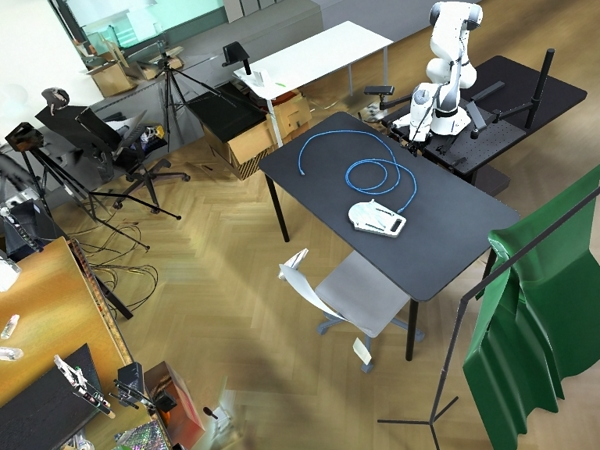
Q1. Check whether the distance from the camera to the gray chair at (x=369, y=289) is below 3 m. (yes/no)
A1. yes

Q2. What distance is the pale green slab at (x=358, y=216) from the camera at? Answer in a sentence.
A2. The pale green slab at (x=358, y=216) sits 2.11 m from the camera.

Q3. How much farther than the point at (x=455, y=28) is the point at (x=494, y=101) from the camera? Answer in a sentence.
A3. The difference in camera distance, the point at (x=494, y=101) minus the point at (x=455, y=28), is 0.81 m.

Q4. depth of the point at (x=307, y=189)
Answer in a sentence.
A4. The point at (x=307, y=189) has a depth from the camera of 2.33 m.

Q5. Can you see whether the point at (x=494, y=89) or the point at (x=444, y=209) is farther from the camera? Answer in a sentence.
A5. Seen from the camera, of the point at (x=494, y=89) and the point at (x=444, y=209) the further one is the point at (x=494, y=89).

